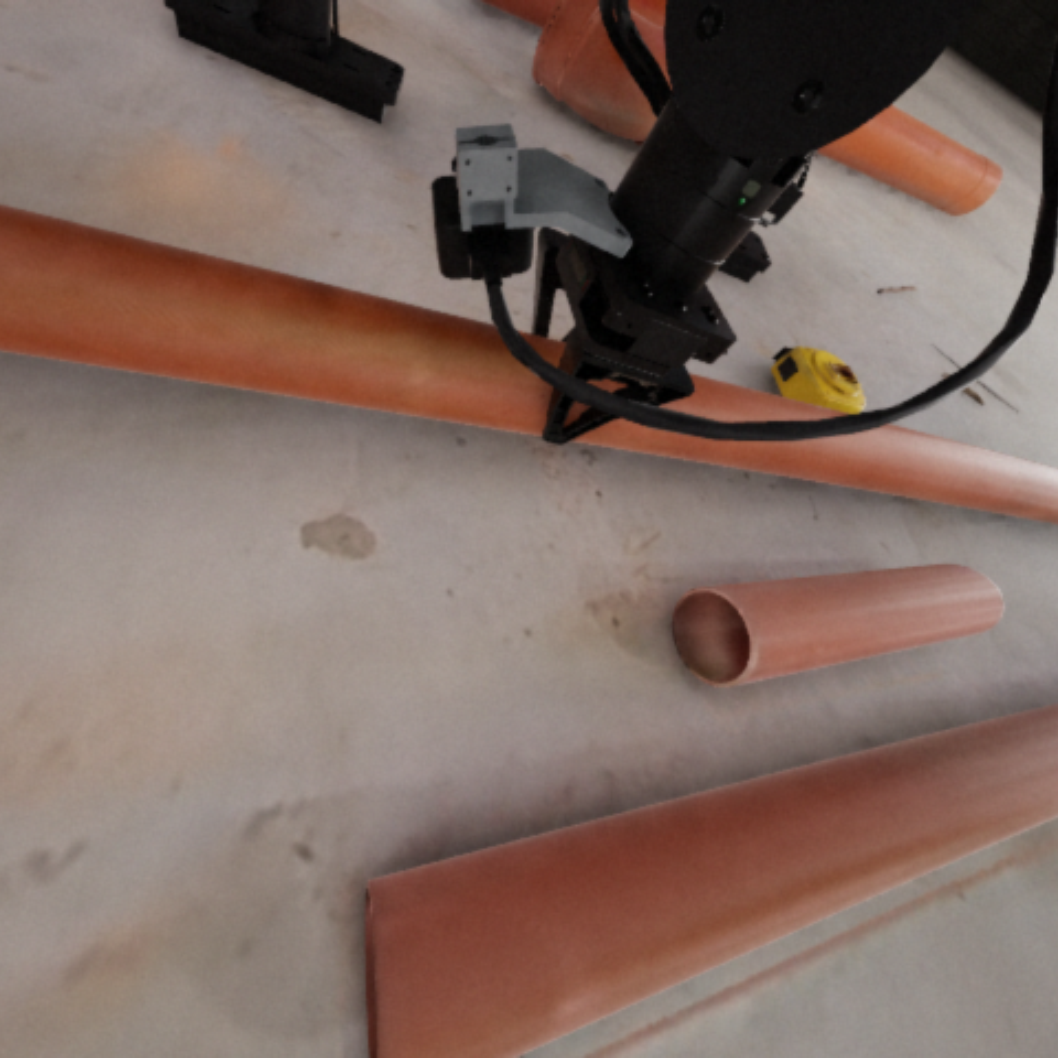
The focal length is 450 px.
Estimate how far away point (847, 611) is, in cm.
26.8
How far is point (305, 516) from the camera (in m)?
0.24
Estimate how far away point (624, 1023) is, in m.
0.19
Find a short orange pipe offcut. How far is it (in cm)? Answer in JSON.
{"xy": [805, 638], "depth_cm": 25.1}
